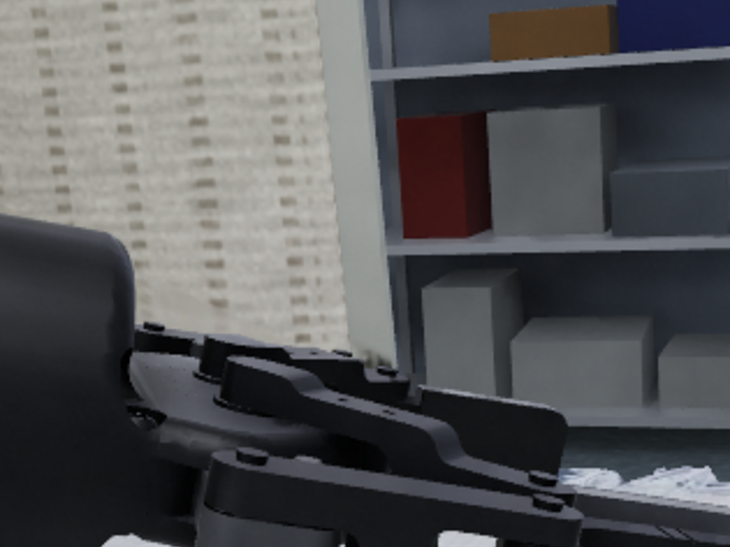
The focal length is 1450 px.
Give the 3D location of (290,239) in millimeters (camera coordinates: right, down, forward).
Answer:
(-53, -24, 1048)

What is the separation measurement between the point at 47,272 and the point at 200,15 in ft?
2.678

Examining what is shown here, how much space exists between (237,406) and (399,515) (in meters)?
0.054

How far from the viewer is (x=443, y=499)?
21.8cm

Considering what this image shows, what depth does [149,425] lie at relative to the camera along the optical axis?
0.796 feet

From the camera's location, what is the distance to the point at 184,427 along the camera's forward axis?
0.243 m

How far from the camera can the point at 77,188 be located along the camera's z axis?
3.569 feet

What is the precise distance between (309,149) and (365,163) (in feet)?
0.140

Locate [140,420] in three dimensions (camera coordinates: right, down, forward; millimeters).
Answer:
(-38, 25, 242)

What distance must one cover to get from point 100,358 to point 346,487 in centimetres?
5.2

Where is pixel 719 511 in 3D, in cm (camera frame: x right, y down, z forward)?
(6.4, 4.3, 25.8)

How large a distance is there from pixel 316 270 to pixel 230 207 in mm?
78

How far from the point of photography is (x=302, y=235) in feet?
3.427

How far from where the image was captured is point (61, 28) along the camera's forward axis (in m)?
1.072

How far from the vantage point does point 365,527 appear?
0.216 metres

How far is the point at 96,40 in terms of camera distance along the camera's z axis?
3.496 feet

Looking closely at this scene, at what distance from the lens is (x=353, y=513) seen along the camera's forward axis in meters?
0.216

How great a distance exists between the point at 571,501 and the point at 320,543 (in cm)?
5.0
